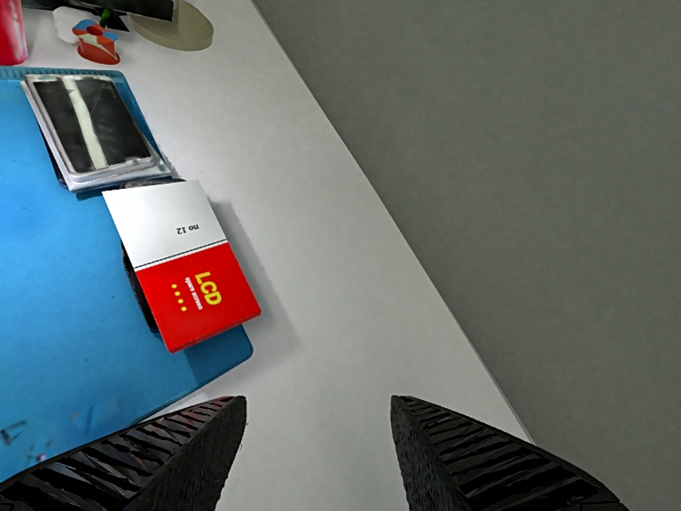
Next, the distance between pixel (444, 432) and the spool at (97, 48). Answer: ~60.1 centimeters
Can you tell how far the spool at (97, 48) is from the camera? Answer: ~44.5 centimeters
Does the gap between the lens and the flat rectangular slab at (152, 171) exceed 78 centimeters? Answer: no
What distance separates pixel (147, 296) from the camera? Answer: ~28.5 centimeters
